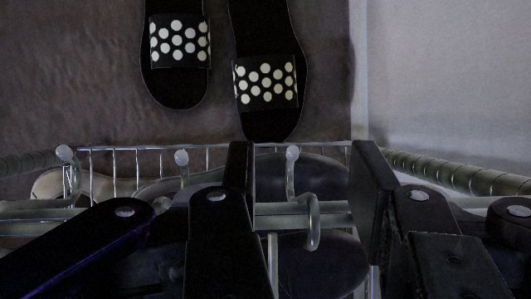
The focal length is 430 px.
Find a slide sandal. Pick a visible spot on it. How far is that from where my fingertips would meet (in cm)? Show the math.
Where the fingertips would meet: pixel (299, 173), depth ≈ 14.0 cm
Slide sandal: pixel (172, 60), depth ≈ 65.0 cm
Ahead = object depth - fingertip depth = 65.0 - 14.0 = 51.0 cm
Right of the fingertips ≈ -15.1 cm
Down from the fingertips ≈ -14.1 cm
Distance = sqrt(ahead^2 + right^2 + down^2) = sqrt(51.0^2 + (-15.1)^2 + (-14.1)^2) = 55.0 cm
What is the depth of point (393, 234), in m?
0.09
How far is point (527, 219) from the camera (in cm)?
8.4
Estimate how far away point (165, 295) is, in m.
0.09
